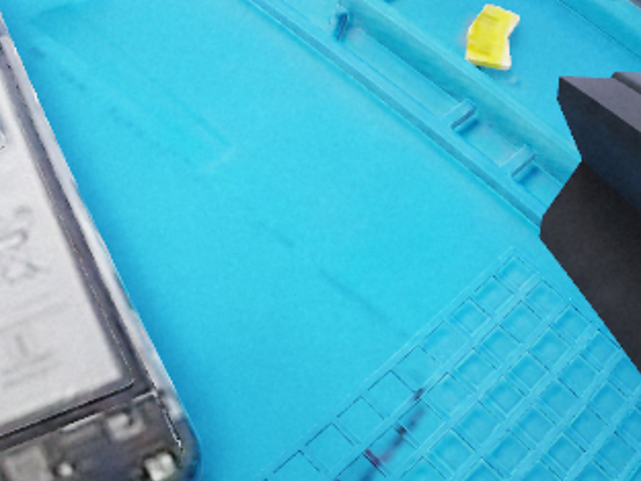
pixel x=553, y=331 distance from viewpoint (centimetres) ... 15.9
closer to viewer pixel x=494, y=469 vs pixel x=218, y=231 ... pixel x=494, y=469
depth at pixel x=510, y=451 (centimetres) ... 14.3
Distance (pixel x=327, y=268, pixel x=510, y=451) (centimetres) ... 5.2
